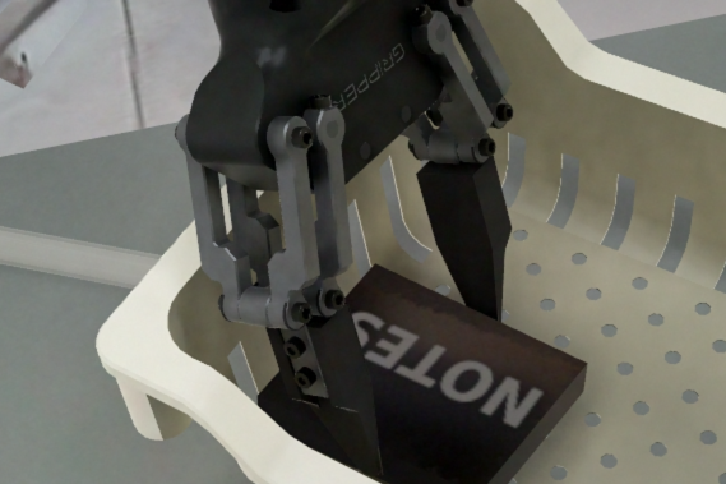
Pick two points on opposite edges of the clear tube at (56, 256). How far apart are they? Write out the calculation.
True span: about 1.3 cm
Endpoints: (54, 274), (60, 237)
Span in the image = sqrt((60 - 54)^2 + (274 - 237)^2) = 37 px
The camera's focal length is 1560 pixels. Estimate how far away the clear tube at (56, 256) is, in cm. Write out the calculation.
Distance from the camera = focal length * true span / span in the image = 1560 * 1.3 / 37 = 54.8 cm
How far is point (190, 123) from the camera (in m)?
0.39
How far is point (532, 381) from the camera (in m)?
0.46
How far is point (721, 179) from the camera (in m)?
0.49
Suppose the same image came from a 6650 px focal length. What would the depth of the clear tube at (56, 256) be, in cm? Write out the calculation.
Distance from the camera = focal length * true span / span in the image = 6650 * 1.3 / 37 = 233.6 cm
